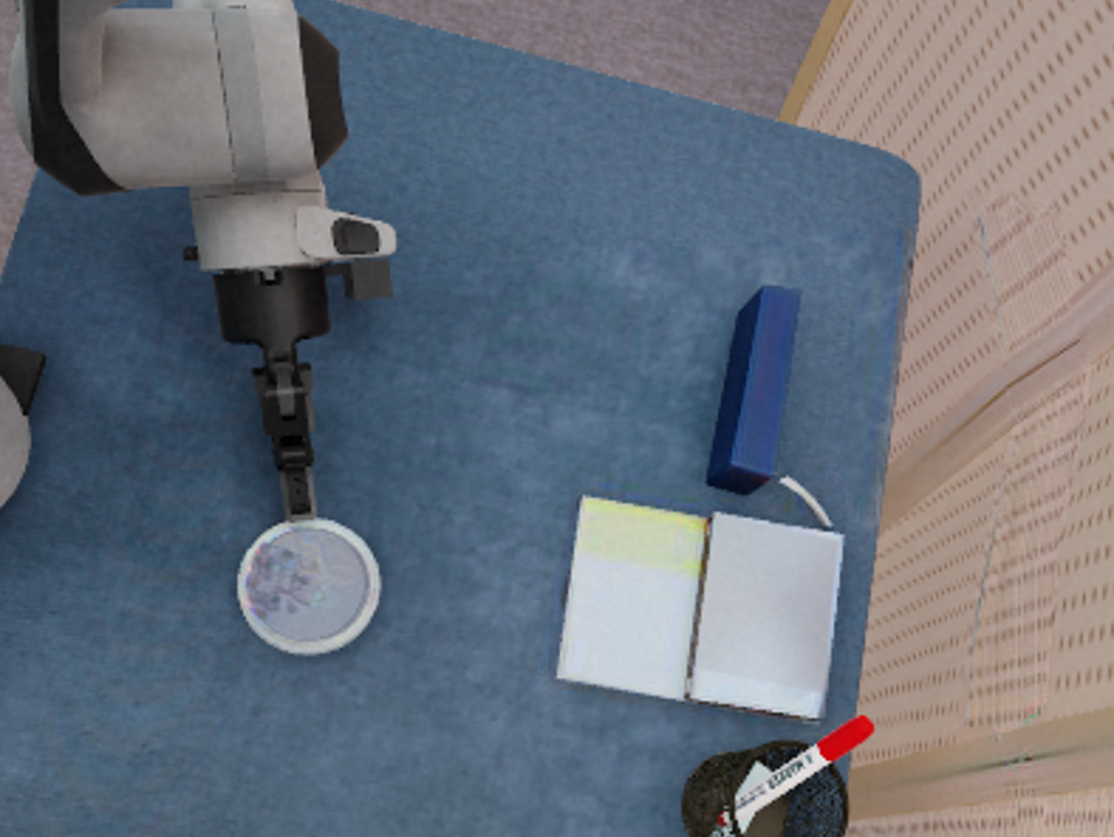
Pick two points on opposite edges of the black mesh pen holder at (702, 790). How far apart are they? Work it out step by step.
True span ≈ 12.5 cm
Edges: (681, 805), (848, 805)
Span in pixels = 848 − 681 = 167 px
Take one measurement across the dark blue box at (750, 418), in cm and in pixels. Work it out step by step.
True span ≈ 17.1 cm
Edges: (738, 494), (773, 285)
Span in pixels = √((773 − 738)² + (494 − 285)²) = 212 px
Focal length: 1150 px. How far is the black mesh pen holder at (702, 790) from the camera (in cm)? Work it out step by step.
Distance from the camera = focal length × true span ÷ span in pixels = 1150 × 12.5 ÷ 167 = 86.1 cm
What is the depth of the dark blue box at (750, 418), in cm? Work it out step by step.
Distance from the camera = focal length × true span ÷ span in pixels = 1150 × 17.1 ÷ 212 = 92.8 cm
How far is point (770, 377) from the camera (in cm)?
90.1
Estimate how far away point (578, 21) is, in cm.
191.4
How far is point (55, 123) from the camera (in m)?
0.604
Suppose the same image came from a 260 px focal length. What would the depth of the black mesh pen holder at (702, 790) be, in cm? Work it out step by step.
Distance from the camera = focal length × true span ÷ span in pixels = 260 × 12.5 ÷ 167 = 19.5 cm
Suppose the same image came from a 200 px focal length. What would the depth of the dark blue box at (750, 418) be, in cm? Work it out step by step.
Distance from the camera = focal length × true span ÷ span in pixels = 200 × 17.1 ÷ 212 = 16.1 cm
